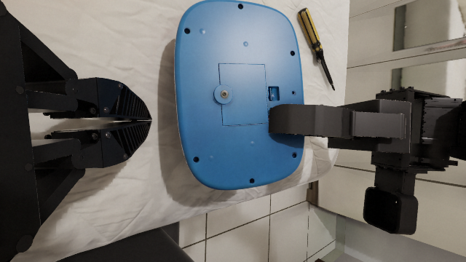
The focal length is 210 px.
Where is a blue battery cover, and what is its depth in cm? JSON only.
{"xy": [251, 98], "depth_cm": 19.8}
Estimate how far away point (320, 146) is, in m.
0.443
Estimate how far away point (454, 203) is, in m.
1.034
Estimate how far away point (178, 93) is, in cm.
18.1
